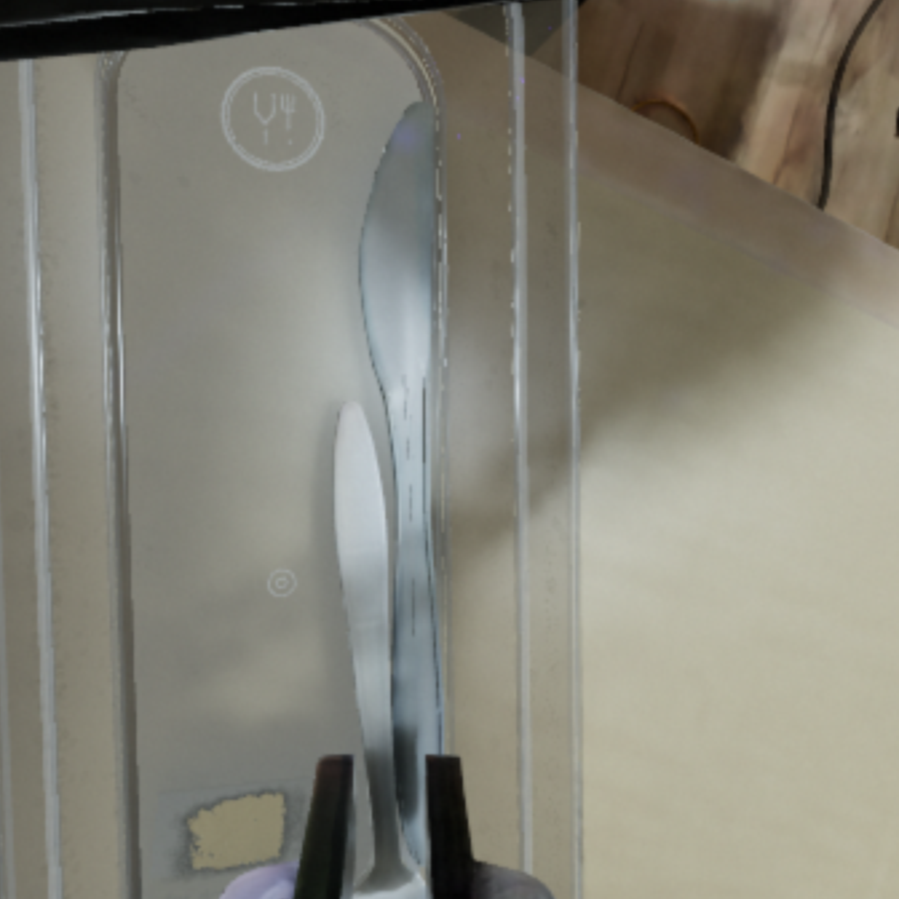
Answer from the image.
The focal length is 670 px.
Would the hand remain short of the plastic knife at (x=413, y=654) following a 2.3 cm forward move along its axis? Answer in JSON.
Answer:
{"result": false}
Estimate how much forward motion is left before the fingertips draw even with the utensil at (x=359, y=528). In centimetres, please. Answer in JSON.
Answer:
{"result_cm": 0.7}
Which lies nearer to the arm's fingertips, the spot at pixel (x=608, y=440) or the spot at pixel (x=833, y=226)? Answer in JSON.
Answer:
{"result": "spot at pixel (x=608, y=440)"}
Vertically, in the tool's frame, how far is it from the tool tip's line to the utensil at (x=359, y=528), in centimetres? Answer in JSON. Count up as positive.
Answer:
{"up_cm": 5.3}
